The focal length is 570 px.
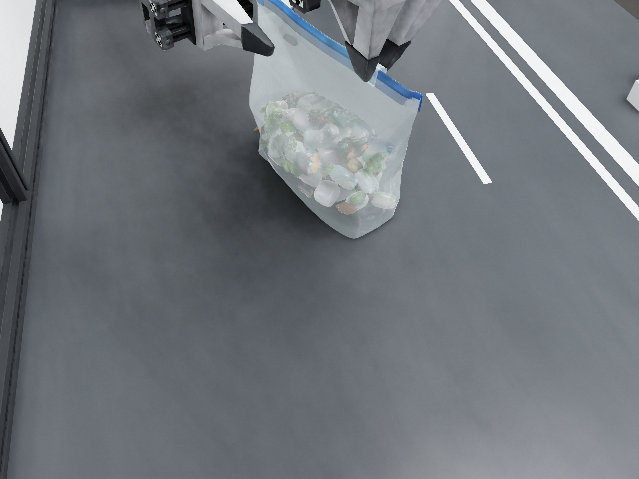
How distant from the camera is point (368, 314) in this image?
440mm

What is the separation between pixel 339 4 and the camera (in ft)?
1.165

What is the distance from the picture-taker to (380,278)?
463 millimetres

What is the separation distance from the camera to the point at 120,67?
0.660m

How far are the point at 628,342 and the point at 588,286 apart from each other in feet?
0.176

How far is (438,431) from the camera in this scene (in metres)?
0.380

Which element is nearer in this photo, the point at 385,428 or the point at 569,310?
the point at 385,428

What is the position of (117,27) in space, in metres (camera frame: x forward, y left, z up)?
(0.719, 0.254, 0.267)

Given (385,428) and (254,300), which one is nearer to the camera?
(385,428)

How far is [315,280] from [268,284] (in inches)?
1.49

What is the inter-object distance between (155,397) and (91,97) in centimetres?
37.2

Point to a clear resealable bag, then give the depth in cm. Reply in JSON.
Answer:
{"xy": [353, 142], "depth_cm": 42.4}

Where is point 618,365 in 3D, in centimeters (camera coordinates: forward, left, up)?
(41.4, -21.7, -9.2)

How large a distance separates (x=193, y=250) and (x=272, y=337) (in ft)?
0.358

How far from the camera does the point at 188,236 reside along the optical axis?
490 millimetres

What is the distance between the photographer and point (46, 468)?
360 millimetres

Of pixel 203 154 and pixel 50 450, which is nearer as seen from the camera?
pixel 50 450

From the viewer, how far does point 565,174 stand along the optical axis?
0.549m
